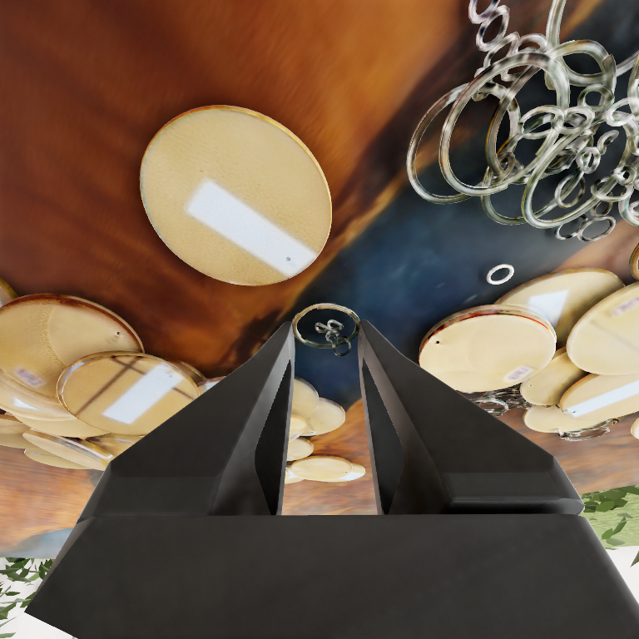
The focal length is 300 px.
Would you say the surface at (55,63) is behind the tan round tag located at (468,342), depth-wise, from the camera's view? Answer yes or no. no
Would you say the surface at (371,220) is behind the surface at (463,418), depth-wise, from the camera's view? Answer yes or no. yes
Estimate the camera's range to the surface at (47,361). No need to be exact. The surface at (47,361) sits 11 centimeters from the camera.
